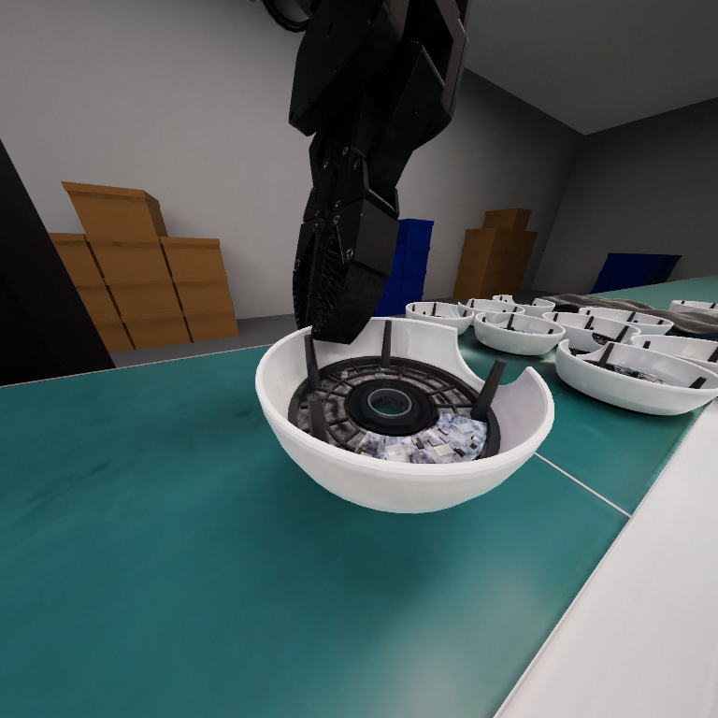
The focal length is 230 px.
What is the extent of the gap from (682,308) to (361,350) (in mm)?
834

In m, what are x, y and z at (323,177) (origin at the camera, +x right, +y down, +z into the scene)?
(-0.020, -0.103, 0.130)

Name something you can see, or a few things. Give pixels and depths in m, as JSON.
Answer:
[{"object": "white cover", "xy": [650, 387], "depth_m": 0.199}]

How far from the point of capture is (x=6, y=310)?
0.279m

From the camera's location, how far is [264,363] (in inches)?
3.79

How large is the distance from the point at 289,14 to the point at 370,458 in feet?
1.600

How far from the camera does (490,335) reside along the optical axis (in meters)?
0.338

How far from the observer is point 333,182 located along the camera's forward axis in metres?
0.131

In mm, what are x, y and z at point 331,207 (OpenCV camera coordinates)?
(-16, -89, 134)

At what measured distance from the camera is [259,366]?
0.305 feet

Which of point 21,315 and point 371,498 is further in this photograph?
point 21,315

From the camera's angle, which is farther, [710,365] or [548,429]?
[710,365]

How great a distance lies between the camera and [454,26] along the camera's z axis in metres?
0.104

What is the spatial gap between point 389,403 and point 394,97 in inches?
5.58

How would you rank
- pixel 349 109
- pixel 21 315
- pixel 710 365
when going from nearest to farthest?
pixel 349 109 → pixel 710 365 → pixel 21 315

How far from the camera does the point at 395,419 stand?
0.350 ft

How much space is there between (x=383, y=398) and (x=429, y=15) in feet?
0.573

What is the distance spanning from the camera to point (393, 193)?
121 mm
